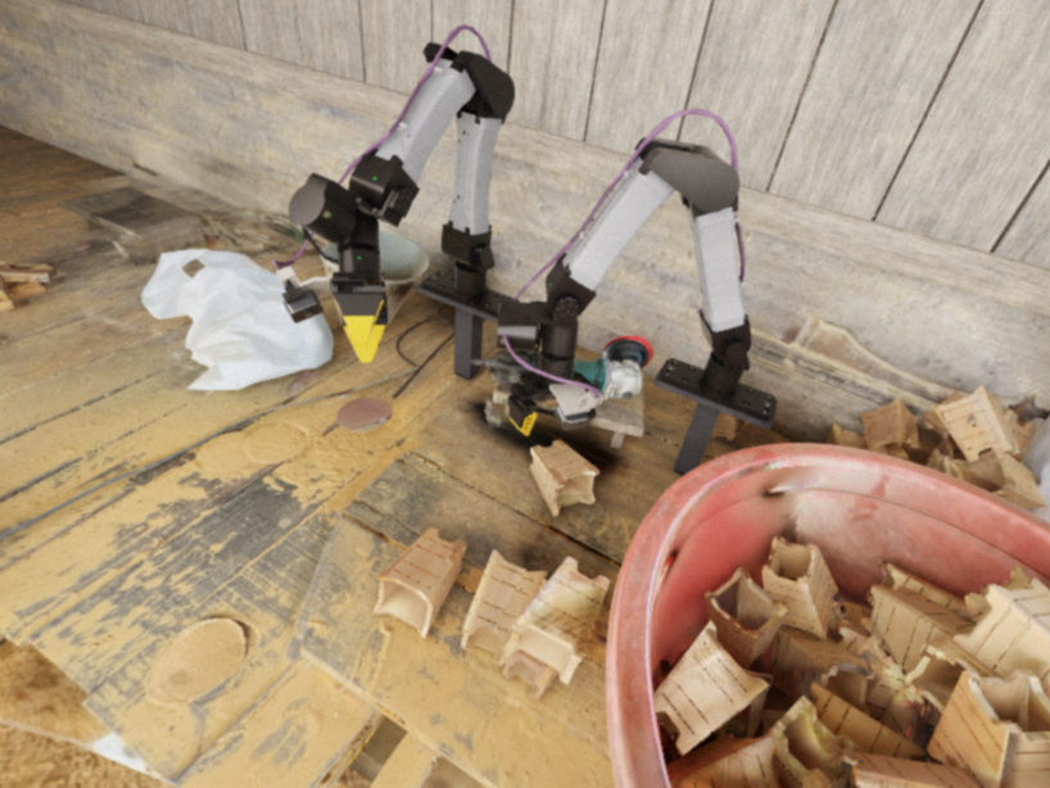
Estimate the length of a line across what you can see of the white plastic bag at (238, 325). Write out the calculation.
True size ≈ 26.6 cm
Edges: (218, 251), (254, 383)
Size in pixels = √((254 - 218)² + (383 - 251)²) = 137 px
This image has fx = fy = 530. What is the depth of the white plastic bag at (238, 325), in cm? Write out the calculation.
Depth = focal length × true size / size in pixels = 530 × 26.6 / 137 = 102.9 cm
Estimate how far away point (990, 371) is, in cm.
101.4
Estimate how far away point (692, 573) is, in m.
0.70
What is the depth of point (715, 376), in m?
0.89
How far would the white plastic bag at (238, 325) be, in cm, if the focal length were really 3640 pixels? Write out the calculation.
Depth = focal length × true size / size in pixels = 3640 × 26.6 / 137 = 706.7 cm
